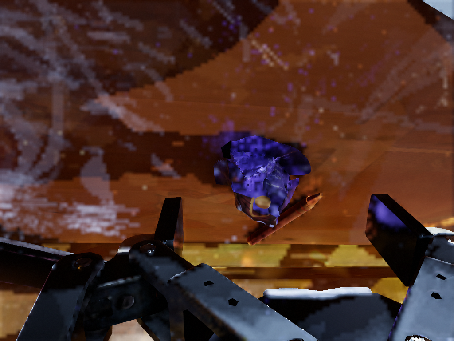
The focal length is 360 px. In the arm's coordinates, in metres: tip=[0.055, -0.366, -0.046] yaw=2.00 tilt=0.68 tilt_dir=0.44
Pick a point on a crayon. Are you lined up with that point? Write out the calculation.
Crayon: at (309, 201)
Going straight down, the gripper lands at: (268, 173)
Offset right in the image ≈ 0.034 m
Offset up in the image ≈ -0.050 m
Image right, in the arm's axes = (cos(yaw), sin(yaw)) = (cos(2.00), sin(2.00)) = (-0.416, 0.909)
Image up, in the arm's axes = (-sin(yaw), cos(yaw)) = (-0.909, -0.416)
Move = offset right × image right + offset up × image up = 0.034 × (-0.416, 0.909) + (-0.050) × (-0.909, -0.416) = (0.031, 0.052) m
Target = tip + move = (0.055, -0.366) + (0.031, 0.052) = (0.086, -0.314) m
Distance to move = √(0.031² + 0.052²) = 0.061 m
Lined up (within 0.02 m)? 0.061 ≥ 0.02, so no
